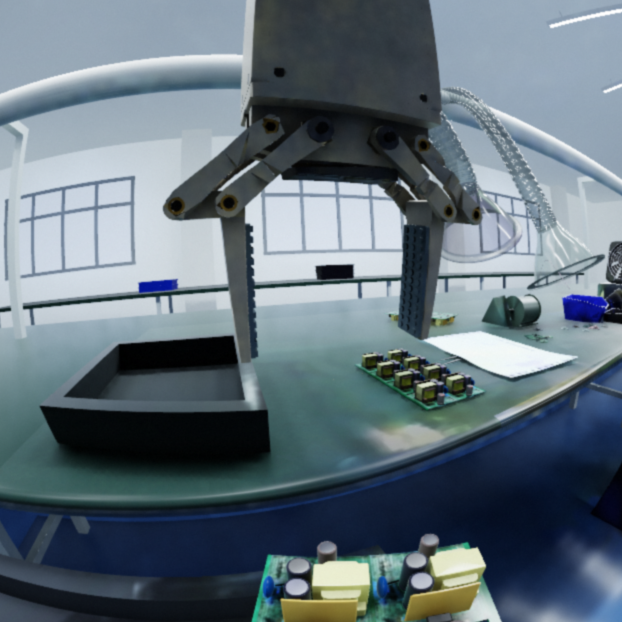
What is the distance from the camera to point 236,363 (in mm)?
426

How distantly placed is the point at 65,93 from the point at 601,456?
7.470 ft

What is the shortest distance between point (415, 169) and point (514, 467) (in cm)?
145.8

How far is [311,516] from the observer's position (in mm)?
973

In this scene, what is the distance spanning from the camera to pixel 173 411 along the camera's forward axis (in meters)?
0.178

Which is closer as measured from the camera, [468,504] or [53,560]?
[53,560]

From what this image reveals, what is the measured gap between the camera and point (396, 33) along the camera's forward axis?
0.097 metres

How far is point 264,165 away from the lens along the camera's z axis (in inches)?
4.10

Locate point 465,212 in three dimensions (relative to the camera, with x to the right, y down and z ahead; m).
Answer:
(0.072, -0.046, 0.134)

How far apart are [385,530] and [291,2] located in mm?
1181

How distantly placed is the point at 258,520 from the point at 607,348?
110.9 cm

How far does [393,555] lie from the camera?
0.092m

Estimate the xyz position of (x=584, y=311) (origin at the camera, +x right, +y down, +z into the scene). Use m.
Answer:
(0.620, 0.002, 0.545)

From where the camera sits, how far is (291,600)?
0.211 feet

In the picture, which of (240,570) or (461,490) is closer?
(240,570)

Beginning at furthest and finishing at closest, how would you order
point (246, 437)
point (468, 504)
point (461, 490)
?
point (461, 490) → point (468, 504) → point (246, 437)

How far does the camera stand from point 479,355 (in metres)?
0.389
